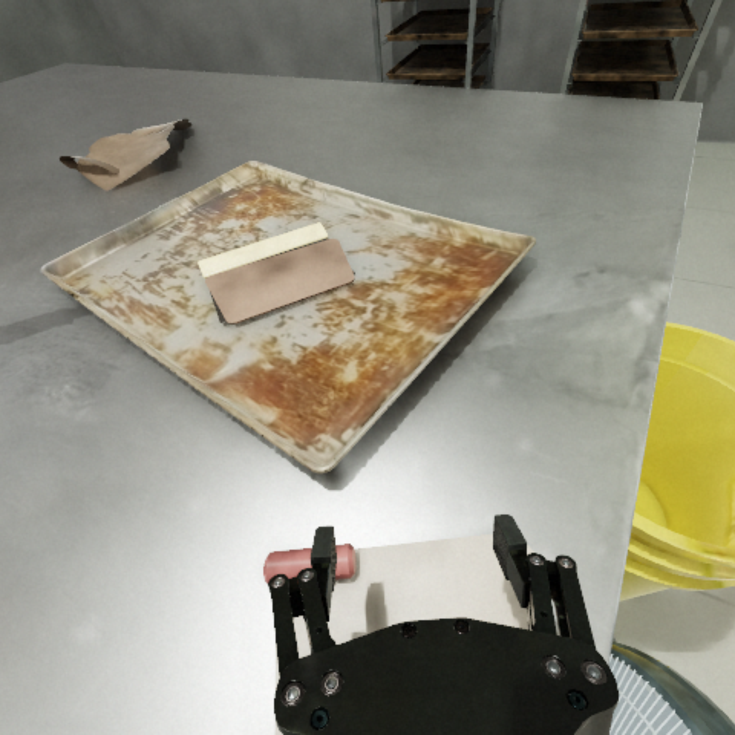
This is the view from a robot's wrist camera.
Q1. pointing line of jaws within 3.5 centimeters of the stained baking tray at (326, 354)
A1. no

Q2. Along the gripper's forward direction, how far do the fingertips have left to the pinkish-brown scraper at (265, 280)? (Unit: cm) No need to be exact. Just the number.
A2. 29

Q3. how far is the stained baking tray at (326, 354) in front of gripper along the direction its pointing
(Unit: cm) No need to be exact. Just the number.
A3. 20

